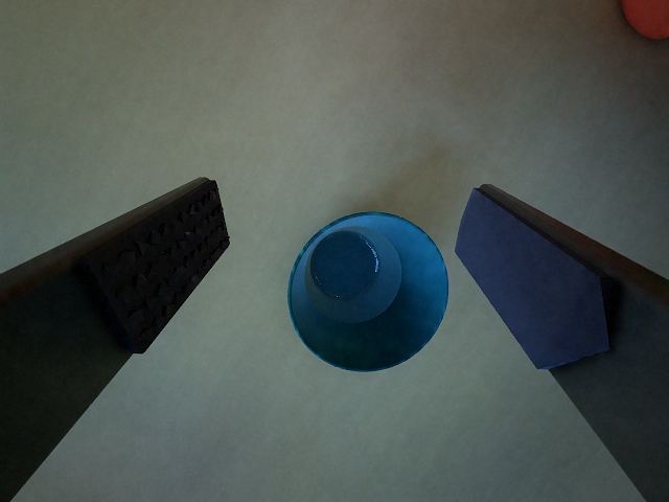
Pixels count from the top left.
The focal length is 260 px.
**please estimate depth for the teal plastic cup at x=388, y=265
Report lengths in cm. No need to be exact. Just the number.**
16

**How wide is the teal plastic cup at x=388, y=265 where the fingers would close on it (cm)? No need to be exact. Just the number.**
8

